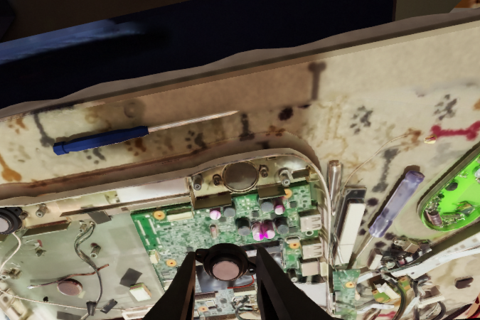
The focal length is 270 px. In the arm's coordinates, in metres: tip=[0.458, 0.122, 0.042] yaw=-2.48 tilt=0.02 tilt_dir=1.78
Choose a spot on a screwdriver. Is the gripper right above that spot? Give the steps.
Screwdriver: at (102, 139)
Spot straight below the gripper: (222, 192)
Error right in the picture: about -0.072 m
Error up in the picture: about 0.041 m
Picture right, in the arm's axes = (cos(yaw), sin(yaw)) = (cos(-2.48), sin(-2.48)) = (-0.789, -0.614)
Picture up, in the arm's axes = (-sin(yaw), cos(yaw)) = (0.614, -0.789)
Move = error right * picture right + error up * picture up = -0.072 * (-0.789, -0.614) + 0.041 * (0.614, -0.789) = (0.082, 0.012) m
New position = tip + move = (0.458, 0.122) + (0.082, 0.012) = (0.540, 0.134) m
Length of the move = sqrt(0.082^2 + 0.012^2) = 0.083 m
Lined up (within 0.02 m)? 0.083 >= 0.02, so no
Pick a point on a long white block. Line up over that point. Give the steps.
Long white block: at (355, 203)
Spot straight below the gripper: (222, 192)
Error right in the picture: about 0.090 m
Error up in the picture: about -0.007 m
Picture right, in the arm's axes = (cos(yaw), sin(yaw)) = (cos(-2.48), sin(-2.48)) = (-0.789, -0.614)
Picture up, in the arm's axes = (-sin(yaw), cos(yaw)) = (0.614, -0.789)
Move = error right * picture right + error up * picture up = 0.090 * (-0.789, -0.614) + (-0.007) * (0.614, -0.789) = (-0.075, -0.050) m
New position = tip + move = (0.458, 0.122) + (-0.075, -0.050) = (0.383, 0.072) m
Length of the move = sqrt((-0.075)^2 + (-0.050)^2) = 0.090 m
Already lined up (within 0.02 m)? 0.090 >= 0.02, so no
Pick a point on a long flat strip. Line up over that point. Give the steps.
Long flat strip: at (453, 246)
Spot straight below the gripper: (222, 192)
Error right in the picture: about 0.172 m
Error up in the picture: about -0.046 m
Picture right, in the arm's axes = (cos(yaw), sin(yaw)) = (cos(-2.48), sin(-2.48)) = (-0.789, -0.614)
Picture up, in the arm's axes = (-sin(yaw), cos(yaw)) = (0.614, -0.789)
Move = error right * picture right + error up * picture up = 0.172 * (-0.789, -0.614) + (-0.046) * (0.614, -0.789) = (-0.164, -0.069) m
New position = tip + move = (0.458, 0.122) + (-0.164, -0.069) = (0.294, 0.053) m
Length of the move = sqrt((-0.164)^2 + (-0.069)^2) = 0.178 m
Already lined up (within 0.02 m)? 0.178 >= 0.02, so no
